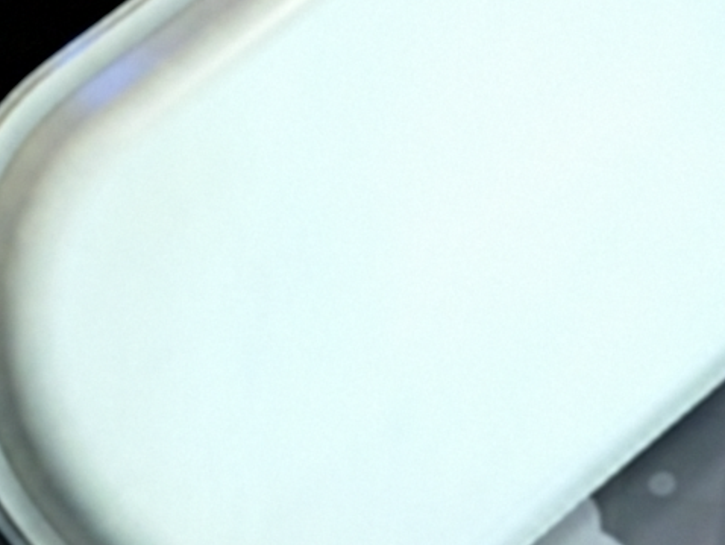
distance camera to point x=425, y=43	50.5 centimetres.
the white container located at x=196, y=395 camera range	49.0 centimetres.
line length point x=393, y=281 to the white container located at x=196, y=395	6.6 centimetres.
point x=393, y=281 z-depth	50.5 centimetres.
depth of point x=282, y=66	49.4 centimetres.
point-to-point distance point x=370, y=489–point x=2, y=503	11.0 centimetres.
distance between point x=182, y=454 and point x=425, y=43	13.6 centimetres.
